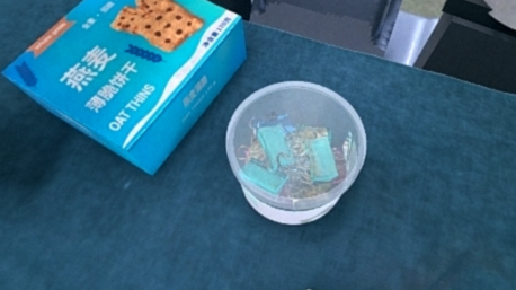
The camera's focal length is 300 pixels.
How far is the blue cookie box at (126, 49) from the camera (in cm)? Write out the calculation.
Actual span ≈ 14.6 cm
Edge pixels: (74, 7), (203, 111)
Span in the image = √((203 - 74)² + (111 - 7)²) = 166 px
Distance = focal length × actual span / span in the image = 300 × 14.6 / 166 = 26.4 cm
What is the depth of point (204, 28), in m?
0.269
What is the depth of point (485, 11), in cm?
33.8
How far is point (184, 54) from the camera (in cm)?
25.9
